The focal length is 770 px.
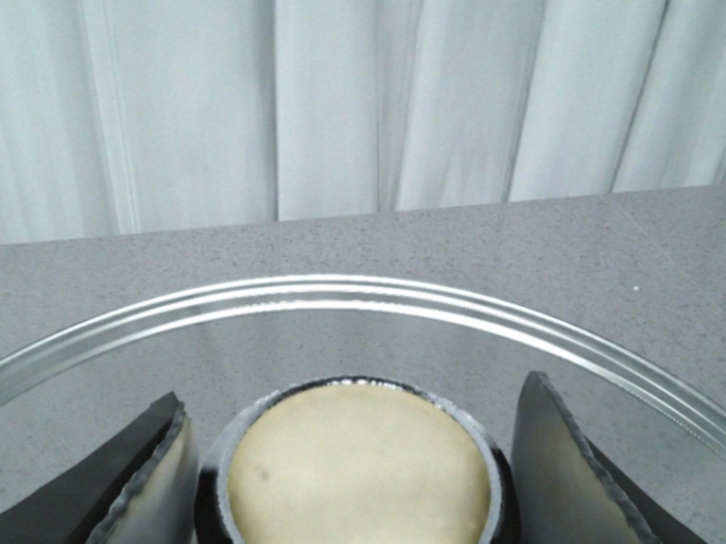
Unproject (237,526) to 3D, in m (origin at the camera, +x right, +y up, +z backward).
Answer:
(-0.016, -0.033, -0.100)

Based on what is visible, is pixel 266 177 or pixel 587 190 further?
pixel 587 190

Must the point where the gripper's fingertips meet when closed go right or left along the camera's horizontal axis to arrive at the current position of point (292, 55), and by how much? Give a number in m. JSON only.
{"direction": "left", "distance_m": 0.045}

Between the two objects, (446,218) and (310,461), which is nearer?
(310,461)

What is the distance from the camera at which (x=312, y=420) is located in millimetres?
113

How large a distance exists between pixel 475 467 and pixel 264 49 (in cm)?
45.5

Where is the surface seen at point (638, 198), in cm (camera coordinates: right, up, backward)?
(22.5, 6.0, -62.6)

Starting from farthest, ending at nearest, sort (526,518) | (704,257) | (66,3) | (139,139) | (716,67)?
1. (716,67)
2. (704,257)
3. (139,139)
4. (66,3)
5. (526,518)

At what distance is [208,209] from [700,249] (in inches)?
14.34

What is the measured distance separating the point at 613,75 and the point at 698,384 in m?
0.246

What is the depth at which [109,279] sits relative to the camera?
50.0cm

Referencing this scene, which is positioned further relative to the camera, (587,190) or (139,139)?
(587,190)

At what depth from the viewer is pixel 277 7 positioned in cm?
48.2

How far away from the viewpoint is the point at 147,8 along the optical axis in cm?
46.6

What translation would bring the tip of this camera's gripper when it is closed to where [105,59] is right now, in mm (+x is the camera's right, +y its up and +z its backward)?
(-159, 159, -361)

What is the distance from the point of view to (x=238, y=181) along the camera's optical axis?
564mm

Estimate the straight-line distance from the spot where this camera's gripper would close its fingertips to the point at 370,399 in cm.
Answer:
0.9

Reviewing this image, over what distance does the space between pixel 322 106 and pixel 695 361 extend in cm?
29.1

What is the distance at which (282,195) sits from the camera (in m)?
0.562

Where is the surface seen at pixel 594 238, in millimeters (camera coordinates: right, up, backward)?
(173, 25, -573)

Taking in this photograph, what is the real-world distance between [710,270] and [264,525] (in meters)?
0.519

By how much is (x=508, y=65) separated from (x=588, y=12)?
65 millimetres

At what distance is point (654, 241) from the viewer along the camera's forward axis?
57.5 cm

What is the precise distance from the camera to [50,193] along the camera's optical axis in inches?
20.74

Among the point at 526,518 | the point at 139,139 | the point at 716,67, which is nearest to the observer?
the point at 526,518

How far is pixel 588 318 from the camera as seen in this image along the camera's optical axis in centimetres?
49.4

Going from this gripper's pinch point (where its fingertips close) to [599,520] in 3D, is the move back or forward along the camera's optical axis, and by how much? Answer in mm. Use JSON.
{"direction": "back", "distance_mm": 31}
